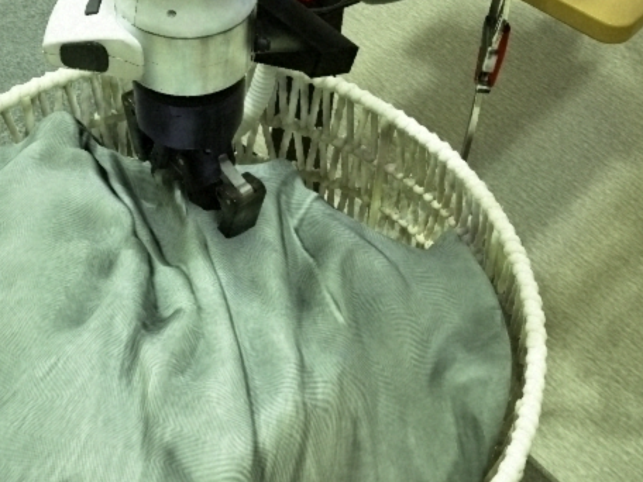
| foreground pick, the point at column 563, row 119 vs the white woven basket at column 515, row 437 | the white woven basket at column 515, row 437 |
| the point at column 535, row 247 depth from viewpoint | 175 centimeters |
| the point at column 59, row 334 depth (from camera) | 68 centimeters |
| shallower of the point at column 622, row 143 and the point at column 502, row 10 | the point at column 502, row 10 |
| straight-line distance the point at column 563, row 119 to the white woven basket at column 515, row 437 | 139 centimeters |
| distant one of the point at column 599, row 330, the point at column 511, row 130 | the point at column 511, row 130 |
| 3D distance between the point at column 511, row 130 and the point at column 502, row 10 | 94 centimeters |
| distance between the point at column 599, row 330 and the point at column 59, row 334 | 115 centimeters |
